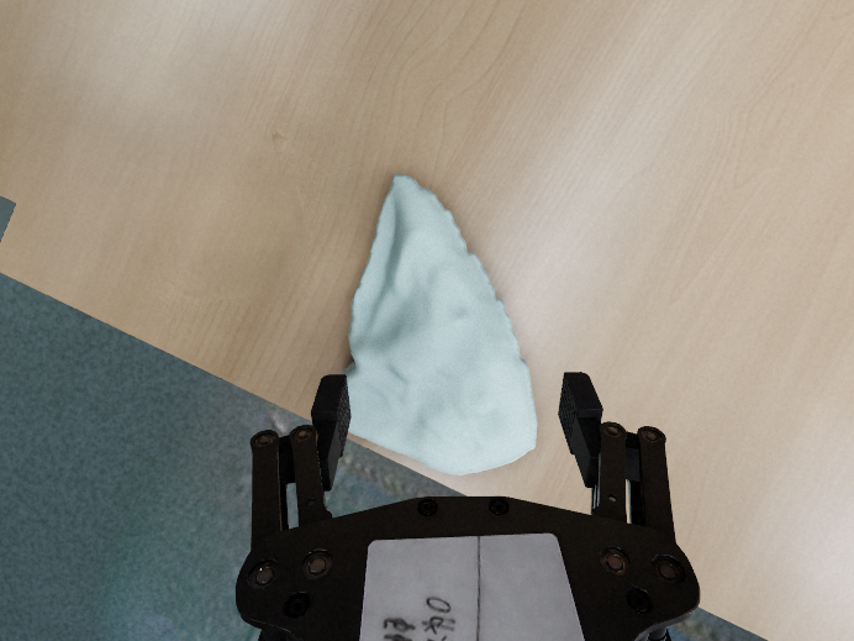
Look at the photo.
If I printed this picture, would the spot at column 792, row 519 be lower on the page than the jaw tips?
Yes.
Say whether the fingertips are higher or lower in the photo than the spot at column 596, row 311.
Lower.
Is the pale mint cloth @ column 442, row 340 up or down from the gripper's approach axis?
Down.
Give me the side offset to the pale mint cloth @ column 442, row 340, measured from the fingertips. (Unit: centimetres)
Left 0.3cm.
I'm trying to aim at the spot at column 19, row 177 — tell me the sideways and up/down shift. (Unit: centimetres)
Left 22.1cm, up 4.0cm.
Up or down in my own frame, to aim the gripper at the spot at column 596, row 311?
Down.
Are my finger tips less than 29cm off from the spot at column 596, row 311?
Yes.
